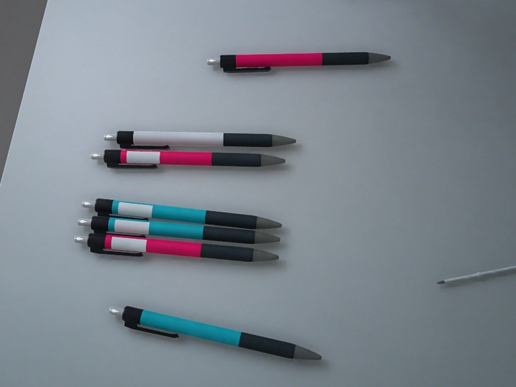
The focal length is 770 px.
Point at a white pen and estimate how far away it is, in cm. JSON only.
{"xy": [182, 137], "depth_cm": 56.2}
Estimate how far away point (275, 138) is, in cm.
56.0
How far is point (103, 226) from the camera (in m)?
0.533
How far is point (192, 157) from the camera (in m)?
0.555
